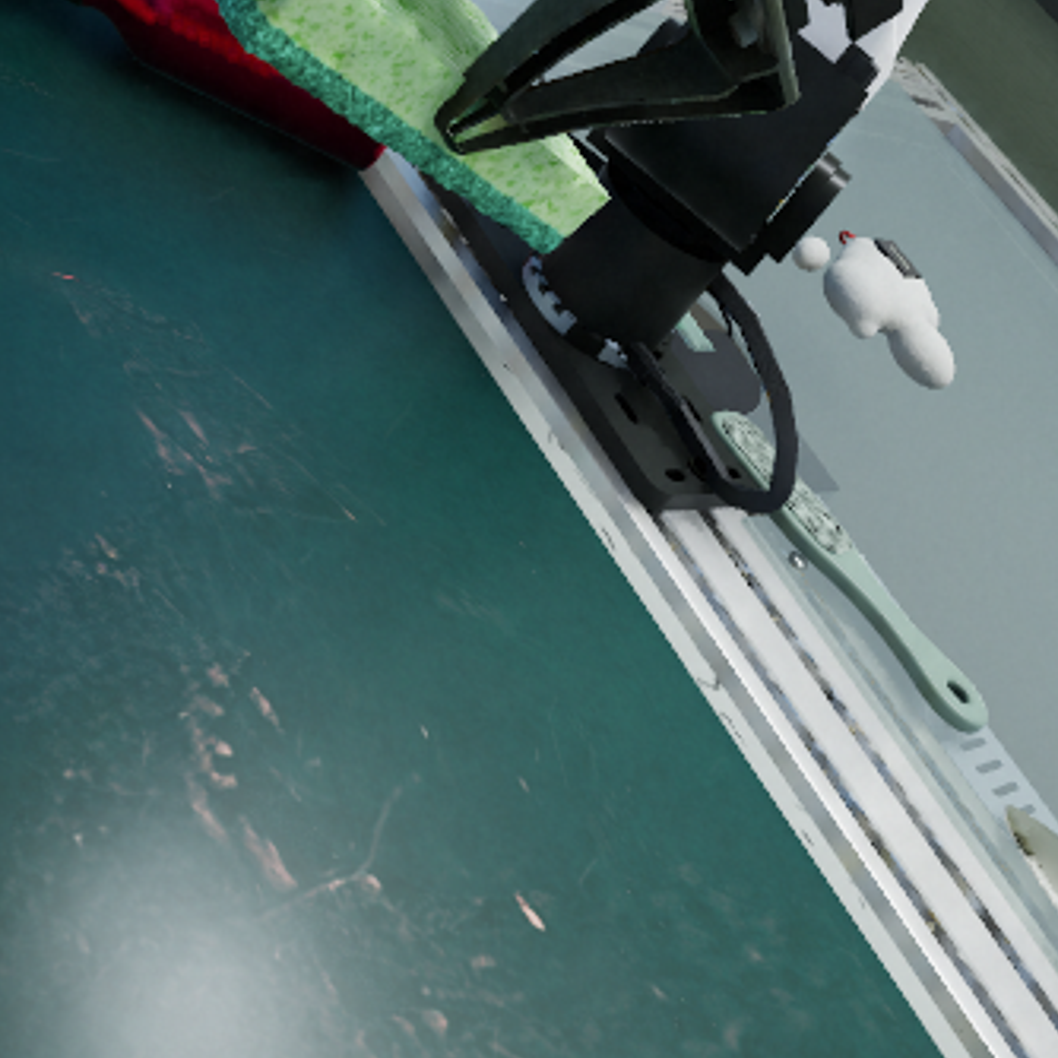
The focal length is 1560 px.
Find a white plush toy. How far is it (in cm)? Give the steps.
Pixel: (898, 289)
Opposite edges: (842, 250), (950, 380)
Size in the image = sqrt((950 - 842)^2 + (380 - 250)^2) = 169 px
Physical size: about 9.0 cm
Distance = focal length * physical size / size in the image = 1560 * 9.0 / 169 = 83.1 cm
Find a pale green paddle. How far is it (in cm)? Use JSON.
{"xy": [961, 698], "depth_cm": 62.7}
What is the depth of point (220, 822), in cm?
39.6
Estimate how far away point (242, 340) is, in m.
0.53
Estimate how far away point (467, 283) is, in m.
0.64
